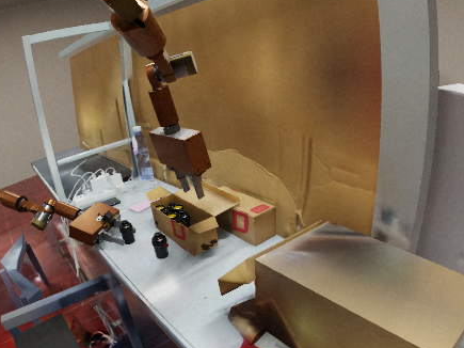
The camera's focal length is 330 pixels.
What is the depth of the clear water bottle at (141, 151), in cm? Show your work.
Actual size ≈ 20.8 cm
Opposite edges: (137, 132), (147, 180)
Apparent size = √((147 - 137)² + (180 - 132)²) = 49 px
Depth = focal length × actual size / apparent size = 330 × 20.8 / 49 = 140.1 cm
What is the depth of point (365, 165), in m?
0.584
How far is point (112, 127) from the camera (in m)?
1.570
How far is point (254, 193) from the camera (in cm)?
92.9
